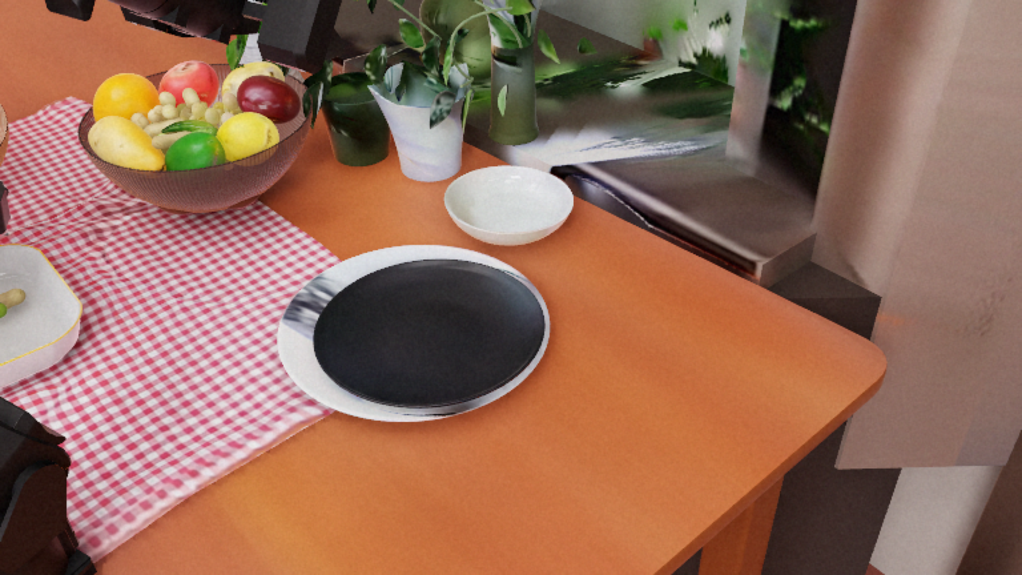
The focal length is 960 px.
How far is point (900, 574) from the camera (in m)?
1.565
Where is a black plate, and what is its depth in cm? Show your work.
Position in the image: (426, 334)
Edges: (314, 352), (544, 314)
Apparent span = √((544 − 314)² + (352 − 314)²) = 233 px
Real span ≈ 22.1 cm
Distance = focal length × real span / apparent span = 960 × 22.1 / 233 = 91.1 cm
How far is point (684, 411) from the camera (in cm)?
85.9
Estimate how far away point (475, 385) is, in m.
0.863
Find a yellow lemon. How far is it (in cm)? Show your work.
Position in the image: (245, 141)
Edges: (222, 145), (271, 122)
Apparent span = √((271 − 222)² + (145 − 122)²) = 54 px
Real span ≈ 5.8 cm
Distance = focal length × real span / apparent span = 960 × 5.8 / 54 = 103.1 cm
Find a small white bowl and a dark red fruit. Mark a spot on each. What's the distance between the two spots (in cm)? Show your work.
Small white bowl: at (490, 209), depth ≈ 111.7 cm
Dark red fruit: at (286, 105), depth ≈ 106.7 cm
Offset in the image plane ≈ 25.2 cm
Depth offset = 111.7 − 106.7 = 5.0 cm
Distance = √(offset in the image plane² + depth offset²) = √(25.2² + 5.0²) = 25.7 cm
